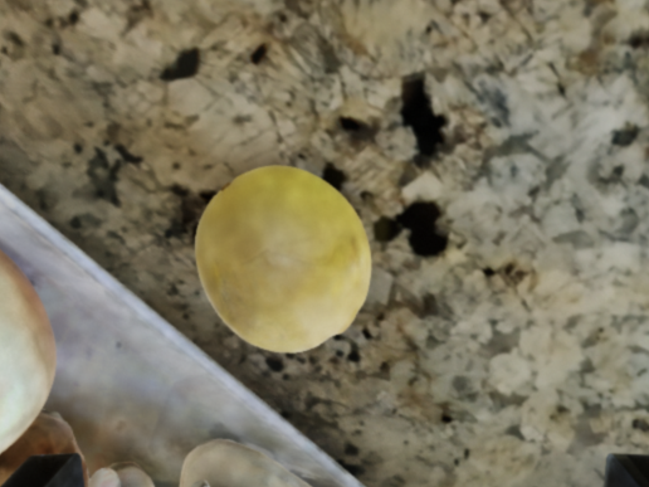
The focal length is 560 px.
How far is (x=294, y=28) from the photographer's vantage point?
7.71 inches

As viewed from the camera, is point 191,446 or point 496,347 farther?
point 191,446

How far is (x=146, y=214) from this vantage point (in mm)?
230

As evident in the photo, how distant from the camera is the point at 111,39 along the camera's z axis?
21.0cm

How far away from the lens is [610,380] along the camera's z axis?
0.214 meters

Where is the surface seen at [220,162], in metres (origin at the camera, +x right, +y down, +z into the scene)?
(-0.040, -0.031, 0.217)

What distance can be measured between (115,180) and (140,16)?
63mm

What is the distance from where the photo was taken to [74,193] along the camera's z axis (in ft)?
0.765

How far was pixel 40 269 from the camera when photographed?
0.782ft

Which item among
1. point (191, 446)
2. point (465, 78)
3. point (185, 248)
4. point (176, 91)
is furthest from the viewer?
point (191, 446)

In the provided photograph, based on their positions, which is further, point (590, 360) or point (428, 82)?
point (590, 360)

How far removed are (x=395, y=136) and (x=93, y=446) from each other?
0.198m

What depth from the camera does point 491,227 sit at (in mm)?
204

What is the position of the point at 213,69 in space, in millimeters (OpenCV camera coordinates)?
(-40, -63, 206)

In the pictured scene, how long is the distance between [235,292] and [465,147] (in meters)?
0.095

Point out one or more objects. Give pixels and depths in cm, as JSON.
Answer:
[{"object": "round yellow fruit", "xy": [254, 240], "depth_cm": 16.7}]

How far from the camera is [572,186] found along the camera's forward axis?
194 millimetres

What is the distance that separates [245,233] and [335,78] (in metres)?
0.069
